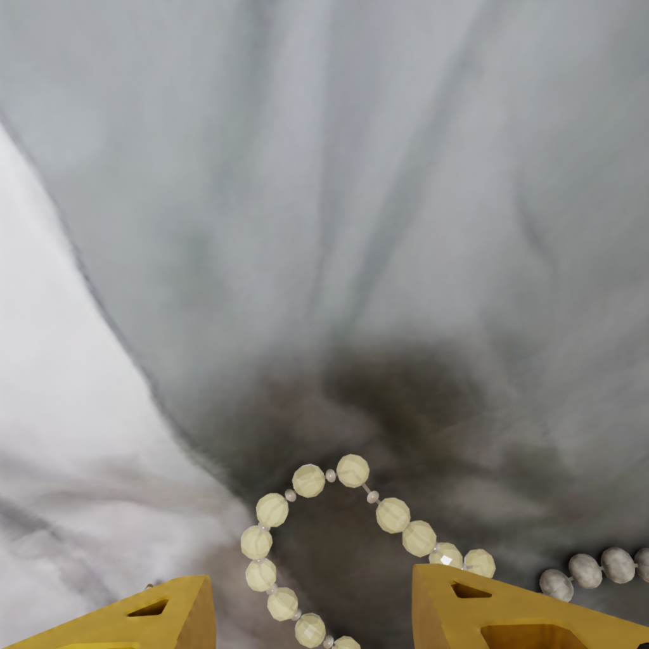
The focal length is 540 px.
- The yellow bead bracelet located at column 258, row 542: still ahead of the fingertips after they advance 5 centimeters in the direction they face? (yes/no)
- no
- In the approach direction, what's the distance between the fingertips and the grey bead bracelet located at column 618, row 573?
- around 3.4 centimeters
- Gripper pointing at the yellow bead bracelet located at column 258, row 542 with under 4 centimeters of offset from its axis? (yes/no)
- yes
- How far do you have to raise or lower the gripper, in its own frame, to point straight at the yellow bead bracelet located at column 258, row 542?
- down by 2.2 centimeters
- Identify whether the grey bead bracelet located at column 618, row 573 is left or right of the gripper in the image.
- right
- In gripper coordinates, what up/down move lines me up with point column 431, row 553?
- down by 2.2 centimeters
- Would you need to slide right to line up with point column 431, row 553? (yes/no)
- yes
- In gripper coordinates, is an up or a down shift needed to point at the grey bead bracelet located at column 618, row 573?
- down
